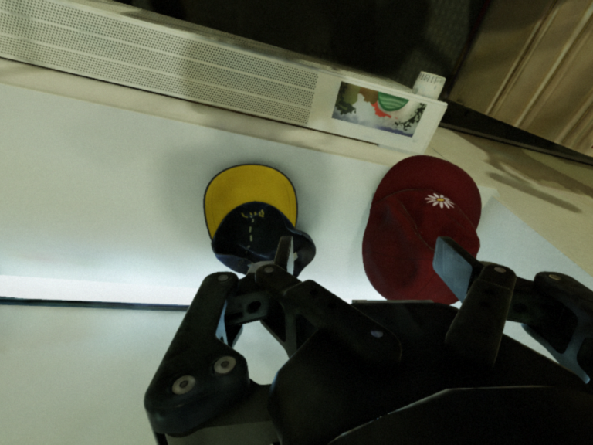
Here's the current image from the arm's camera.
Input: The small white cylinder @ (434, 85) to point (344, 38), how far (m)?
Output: ~0.620 m
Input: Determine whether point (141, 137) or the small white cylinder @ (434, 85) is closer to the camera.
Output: Point (141, 137)
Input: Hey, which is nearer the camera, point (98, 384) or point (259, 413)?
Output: Point (259, 413)
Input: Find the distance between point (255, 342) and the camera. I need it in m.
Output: ~0.588 m
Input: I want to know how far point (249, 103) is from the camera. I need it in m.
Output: ~0.575 m
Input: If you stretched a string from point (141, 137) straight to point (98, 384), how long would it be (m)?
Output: ~0.442 m
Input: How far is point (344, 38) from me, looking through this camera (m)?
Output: ~1.004 m
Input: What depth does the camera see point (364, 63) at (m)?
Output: ~1.052 m
